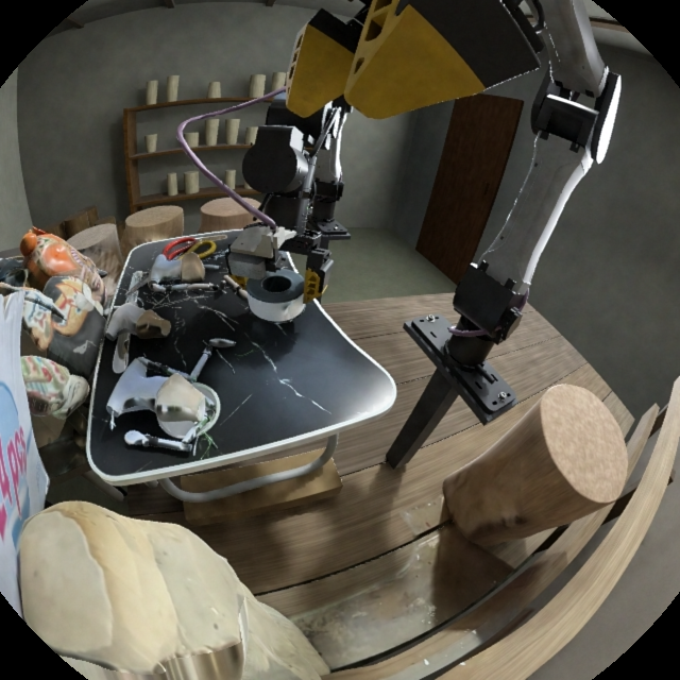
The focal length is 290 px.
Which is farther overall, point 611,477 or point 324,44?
point 611,477

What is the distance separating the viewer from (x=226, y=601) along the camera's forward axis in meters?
0.15

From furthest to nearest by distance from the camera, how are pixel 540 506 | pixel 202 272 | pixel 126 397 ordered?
1. pixel 202 272
2. pixel 540 506
3. pixel 126 397

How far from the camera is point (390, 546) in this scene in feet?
1.61

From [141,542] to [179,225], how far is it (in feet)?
4.11

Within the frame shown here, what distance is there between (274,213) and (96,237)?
4.033 ft

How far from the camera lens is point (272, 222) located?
10.59 inches

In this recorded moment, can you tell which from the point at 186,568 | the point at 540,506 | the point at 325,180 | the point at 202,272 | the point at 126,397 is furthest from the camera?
the point at 325,180

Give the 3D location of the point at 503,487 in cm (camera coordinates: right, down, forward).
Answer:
(26.9, 24.3, 38.6)

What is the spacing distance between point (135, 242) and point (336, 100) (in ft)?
3.20

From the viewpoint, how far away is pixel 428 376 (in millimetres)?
881

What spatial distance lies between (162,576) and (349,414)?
0.26 metres

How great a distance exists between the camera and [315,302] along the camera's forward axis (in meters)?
0.49

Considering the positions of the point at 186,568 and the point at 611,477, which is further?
the point at 611,477

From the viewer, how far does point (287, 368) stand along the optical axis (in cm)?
37.3

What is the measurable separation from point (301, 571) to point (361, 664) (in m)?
0.79

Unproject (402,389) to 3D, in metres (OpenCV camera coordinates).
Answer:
(0.181, 0.144, 0.827)

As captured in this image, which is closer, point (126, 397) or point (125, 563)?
point (125, 563)

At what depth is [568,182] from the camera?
21.6cm

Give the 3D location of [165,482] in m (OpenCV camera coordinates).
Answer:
(-0.290, 0.237, 0.383)

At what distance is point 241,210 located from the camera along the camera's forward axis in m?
1.02

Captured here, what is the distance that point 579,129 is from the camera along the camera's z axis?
0.18m

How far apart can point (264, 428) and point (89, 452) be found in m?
0.21
